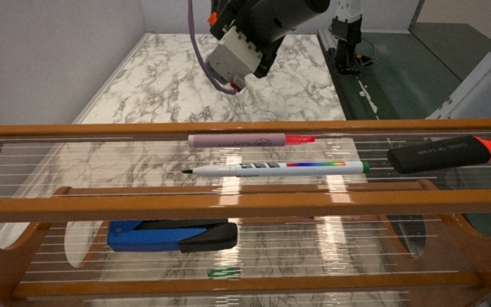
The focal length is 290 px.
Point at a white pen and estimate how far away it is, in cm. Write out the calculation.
Pixel: (264, 167)
Endpoints: (182, 171), (369, 167)
Apparent span = √((369 − 182)² + (171 − 167)²) = 187 px
Real span ≈ 13.7 cm
Depth = focal length × real span / apparent span = 290 × 13.7 / 187 = 21.2 cm
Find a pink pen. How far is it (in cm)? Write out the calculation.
Pixel: (286, 139)
Endpoints: (188, 141), (315, 139)
Apparent span = √((315 − 188)² + (141 − 139)²) = 127 px
Real span ≈ 10.3 cm
Depth = focal length × real span / apparent span = 290 × 10.3 / 127 = 23.5 cm
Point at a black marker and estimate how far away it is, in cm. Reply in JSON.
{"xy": [404, 161], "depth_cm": 21.1}
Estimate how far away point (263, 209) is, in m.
0.190
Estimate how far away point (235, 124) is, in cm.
25.4
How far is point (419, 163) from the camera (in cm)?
21.0
